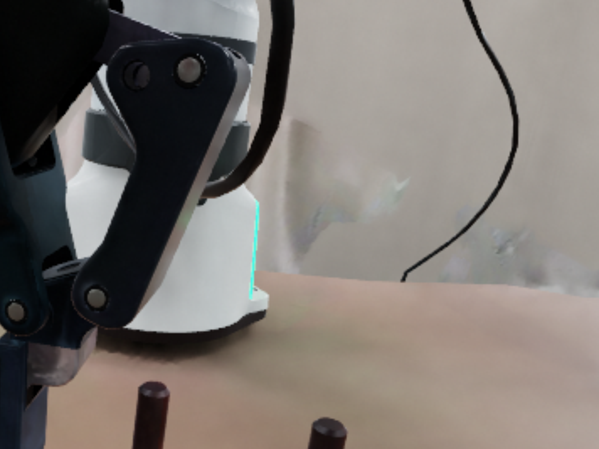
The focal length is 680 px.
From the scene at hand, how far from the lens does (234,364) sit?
46.5 cm

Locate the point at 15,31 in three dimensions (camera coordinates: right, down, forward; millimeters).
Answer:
(-54, -38, 123)

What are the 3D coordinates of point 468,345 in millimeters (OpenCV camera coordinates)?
(122, 99, 597)

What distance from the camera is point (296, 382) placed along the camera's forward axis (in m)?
0.46

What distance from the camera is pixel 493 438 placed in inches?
17.07

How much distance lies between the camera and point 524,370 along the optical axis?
0.56 meters

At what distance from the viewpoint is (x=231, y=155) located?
18.09 inches

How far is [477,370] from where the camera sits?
1.778 ft

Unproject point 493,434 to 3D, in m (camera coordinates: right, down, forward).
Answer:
(0.104, 0.124, 0.438)

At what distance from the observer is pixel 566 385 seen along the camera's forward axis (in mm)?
545

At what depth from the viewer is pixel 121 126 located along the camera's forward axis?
0.26m

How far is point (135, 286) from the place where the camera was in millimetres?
130
